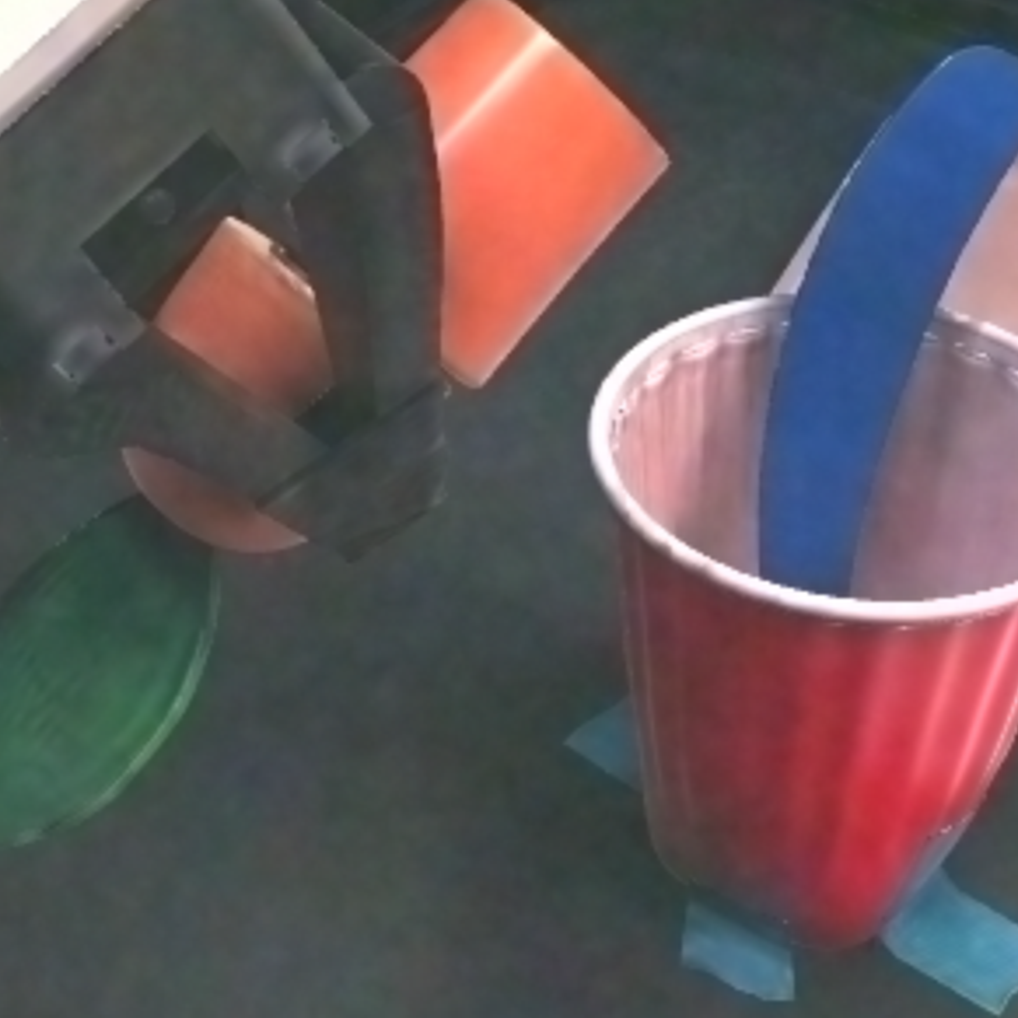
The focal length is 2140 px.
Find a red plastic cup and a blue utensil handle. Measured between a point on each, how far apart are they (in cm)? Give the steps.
Red plastic cup: pixel (799, 725), depth ≈ 39.0 cm
Blue utensil handle: pixel (862, 355), depth ≈ 42.1 cm
Gap across the image ≈ 7.3 cm
Depth gap = 42.1 - 39.0 = 3.1 cm
Total distance = √(gap across the image² + depth gap²) = √(7.3² + 3.1²) = 7.9 cm
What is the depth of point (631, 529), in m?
0.40
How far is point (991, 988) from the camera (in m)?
0.44
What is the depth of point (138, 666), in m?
0.28
